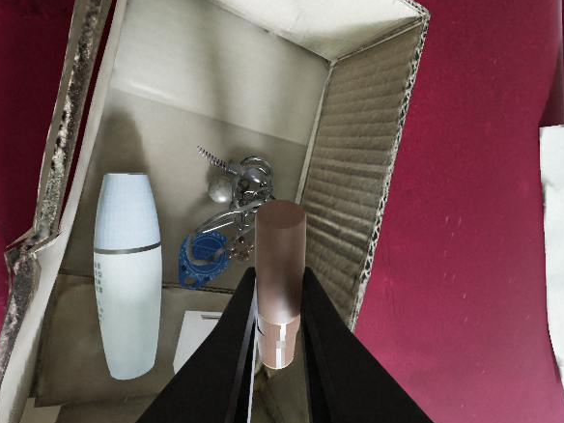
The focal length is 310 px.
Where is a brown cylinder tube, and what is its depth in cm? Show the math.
Pixel: (278, 308)
Edge pixels: (254, 269), (304, 269)
Span in the image = 304 - 254 = 50 px
Actual span: about 1.6 cm
Depth = focal length * actual span / span in the image = 310 * 1.6 / 50 = 9.9 cm
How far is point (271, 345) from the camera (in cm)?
11.5
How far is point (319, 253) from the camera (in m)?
0.154
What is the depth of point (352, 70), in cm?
16.4
